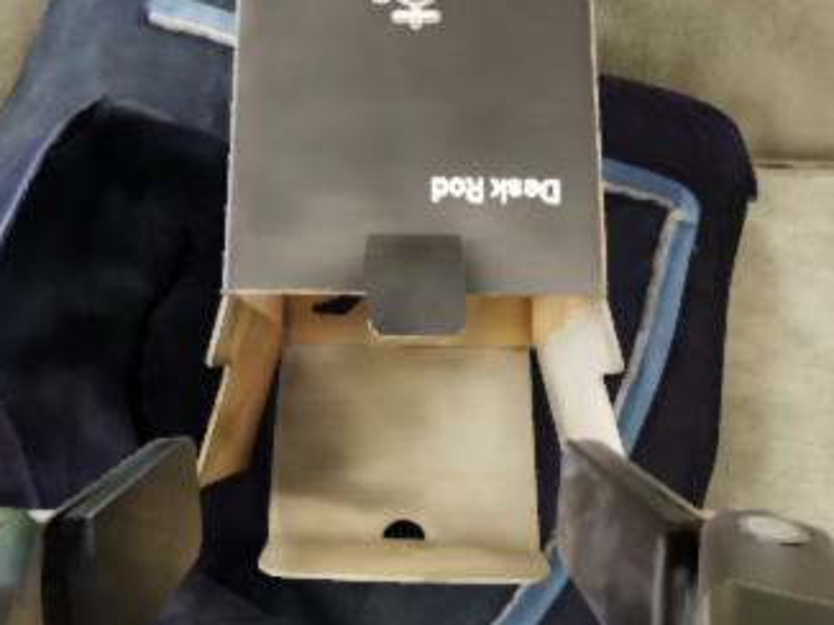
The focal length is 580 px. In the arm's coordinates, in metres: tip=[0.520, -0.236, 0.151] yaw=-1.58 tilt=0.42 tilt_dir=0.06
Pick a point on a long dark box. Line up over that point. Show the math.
Long dark box: at (438, 34)
Going straight down, the gripper lands at: (385, 503)
Error right in the image ≈ 0.015 m
Error up in the image ≈ 0.105 m
Image right, in the arm's axes = (cos(yaw), sin(yaw)) = (cos(-1.58), sin(-1.58)) = (-0.009, -1.000)
Image up, in the arm's axes = (-sin(yaw), cos(yaw)) = (1.000, -0.009)
Move = error right · image right + error up · image up = 0.015 · (-0.009, -1.000) + 0.105 · (1.000, -0.009) = (0.105, -0.016) m
Target = tip + move = (0.520, -0.236) + (0.105, -0.016) = (0.625, -0.252) m
Distance to move = √(0.105² + (-0.016)²) = 0.106 m
Lined up before moving (within 0.02 m)? 0.106 ≥ 0.02, so no
